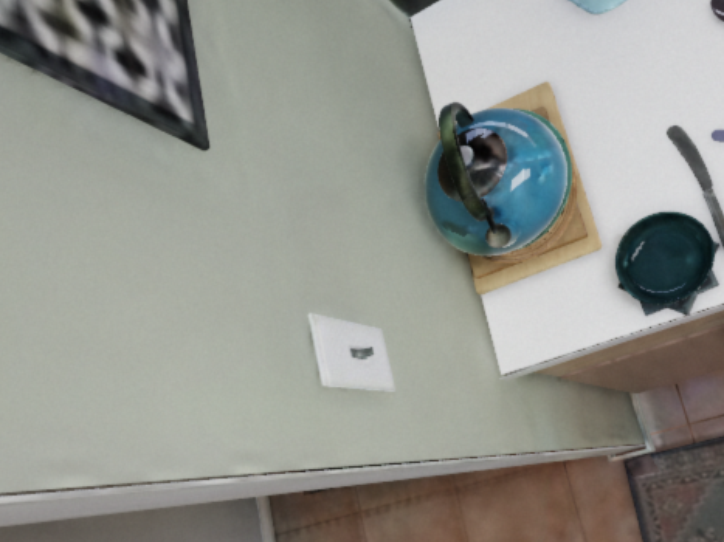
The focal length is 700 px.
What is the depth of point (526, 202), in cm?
92.8
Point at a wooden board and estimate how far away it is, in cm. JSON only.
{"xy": [577, 248], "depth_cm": 101.6}
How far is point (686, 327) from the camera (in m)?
1.10
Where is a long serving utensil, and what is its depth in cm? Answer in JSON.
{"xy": [686, 152], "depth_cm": 97.4}
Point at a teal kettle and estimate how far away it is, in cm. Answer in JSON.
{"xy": [481, 222], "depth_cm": 94.5}
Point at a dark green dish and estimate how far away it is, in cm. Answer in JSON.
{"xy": [648, 250], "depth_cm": 96.7}
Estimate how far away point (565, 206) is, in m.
1.02
